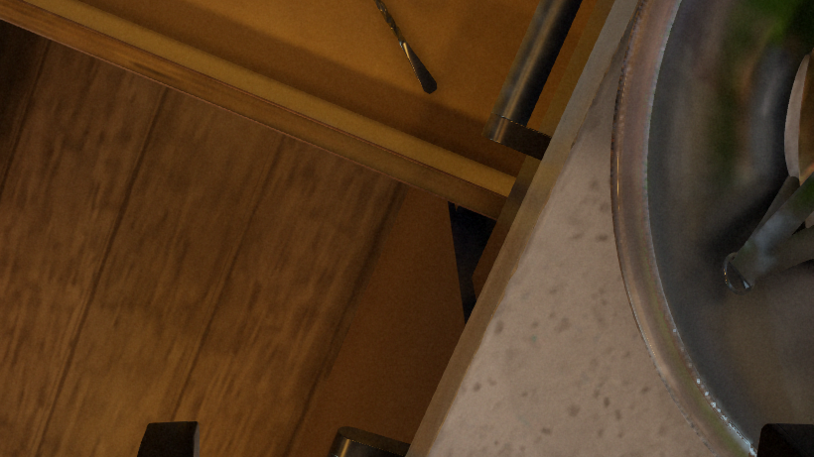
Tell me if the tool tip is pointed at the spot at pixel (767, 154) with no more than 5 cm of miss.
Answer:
No.
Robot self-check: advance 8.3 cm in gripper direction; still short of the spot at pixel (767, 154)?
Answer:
Yes.
